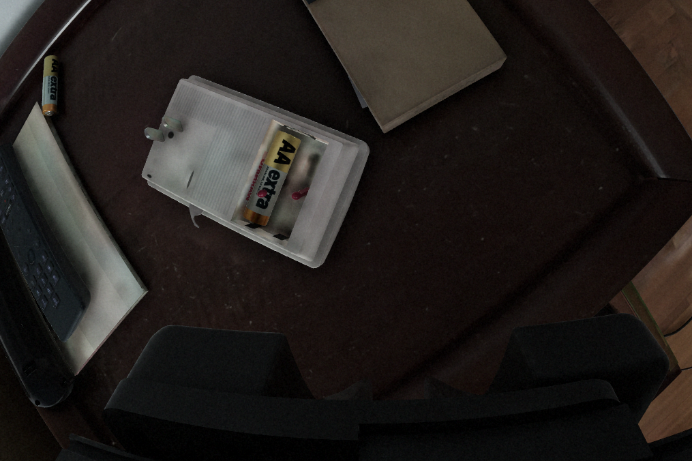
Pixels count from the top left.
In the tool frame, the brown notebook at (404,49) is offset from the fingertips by one centimetre right, twelve centimetres up and twelve centimetres forward.
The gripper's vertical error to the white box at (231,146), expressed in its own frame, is seven centimetres up.
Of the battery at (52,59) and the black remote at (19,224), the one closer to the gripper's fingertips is the black remote.
